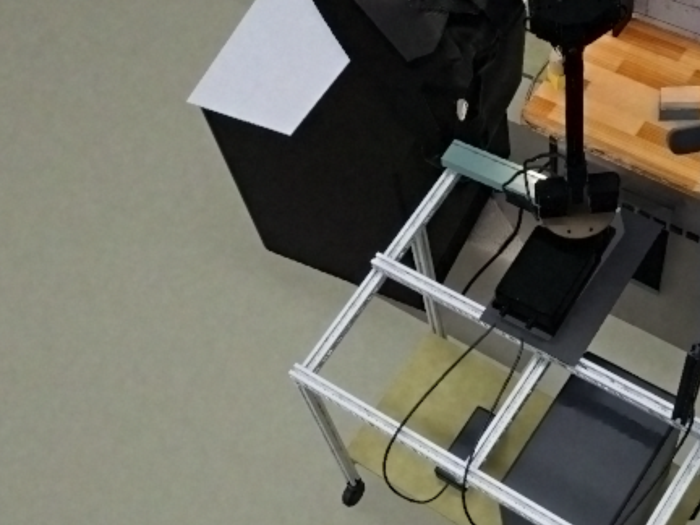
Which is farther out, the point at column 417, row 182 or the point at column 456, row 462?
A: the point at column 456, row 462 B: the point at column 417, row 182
B
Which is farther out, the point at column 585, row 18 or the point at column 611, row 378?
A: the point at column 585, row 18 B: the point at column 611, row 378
B
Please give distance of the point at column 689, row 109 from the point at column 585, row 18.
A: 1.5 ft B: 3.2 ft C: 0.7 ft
A
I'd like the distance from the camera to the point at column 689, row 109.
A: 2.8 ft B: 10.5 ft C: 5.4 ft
C
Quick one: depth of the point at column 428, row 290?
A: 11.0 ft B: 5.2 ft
B
